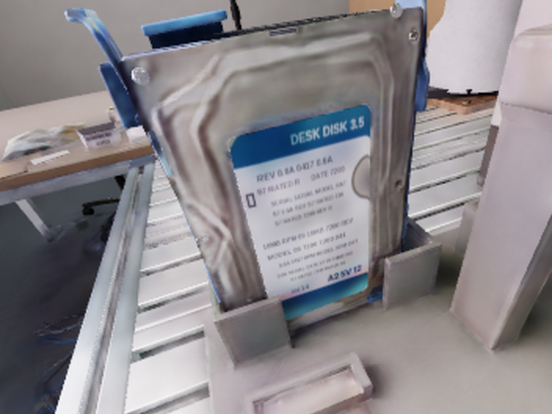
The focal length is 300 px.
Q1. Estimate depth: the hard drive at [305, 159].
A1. 12.0cm

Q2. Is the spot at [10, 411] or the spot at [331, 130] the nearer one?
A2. the spot at [331, 130]

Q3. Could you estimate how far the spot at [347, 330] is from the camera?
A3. 16.7cm

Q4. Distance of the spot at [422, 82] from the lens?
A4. 12.1cm

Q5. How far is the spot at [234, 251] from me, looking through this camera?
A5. 13.3cm

